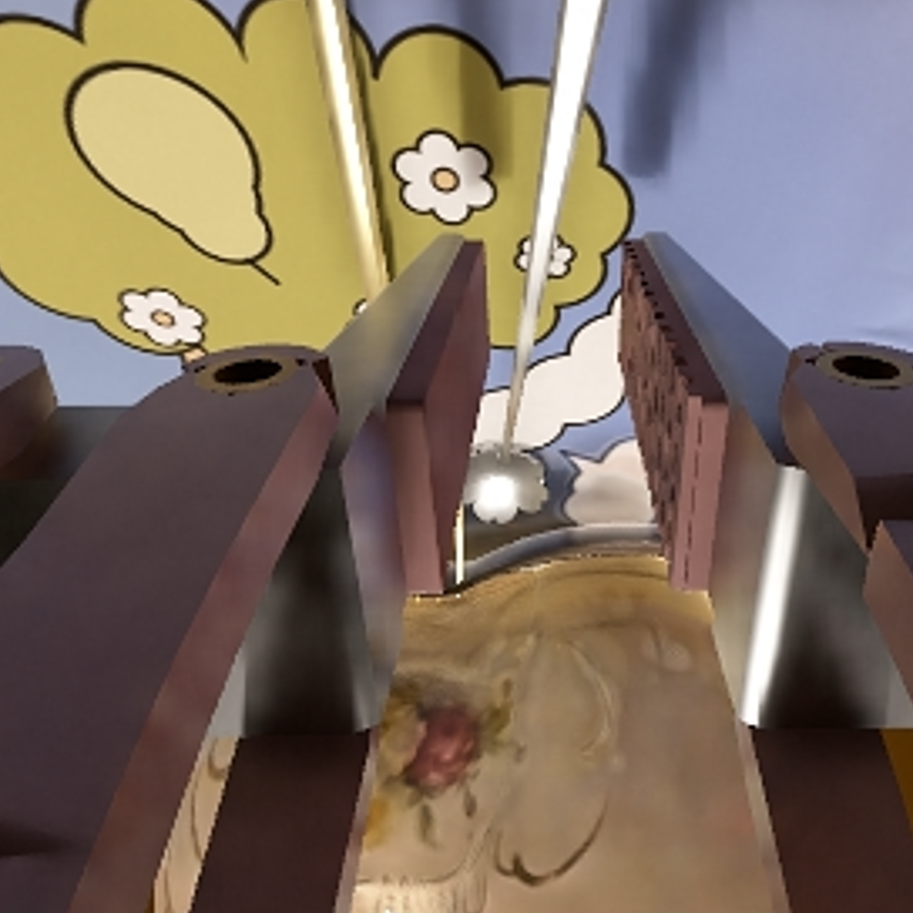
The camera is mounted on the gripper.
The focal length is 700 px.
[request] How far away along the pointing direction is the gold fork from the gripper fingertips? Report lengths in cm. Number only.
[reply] 1.5
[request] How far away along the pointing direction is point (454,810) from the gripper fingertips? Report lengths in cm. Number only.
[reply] 0.7
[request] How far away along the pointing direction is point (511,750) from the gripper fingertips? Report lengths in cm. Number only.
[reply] 1.7
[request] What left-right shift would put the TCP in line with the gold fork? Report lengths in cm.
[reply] left by 3.3
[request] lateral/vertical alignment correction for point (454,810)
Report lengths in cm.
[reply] left by 2.5, down by 13.0
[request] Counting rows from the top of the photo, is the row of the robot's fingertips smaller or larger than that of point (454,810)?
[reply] smaller
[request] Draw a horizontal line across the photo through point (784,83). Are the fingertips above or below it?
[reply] below
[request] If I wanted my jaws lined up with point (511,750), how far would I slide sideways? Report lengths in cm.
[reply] left by 1.1
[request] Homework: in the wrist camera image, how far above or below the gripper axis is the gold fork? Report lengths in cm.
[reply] up by 3.3
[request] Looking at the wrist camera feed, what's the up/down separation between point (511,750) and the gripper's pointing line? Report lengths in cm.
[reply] down by 12.2
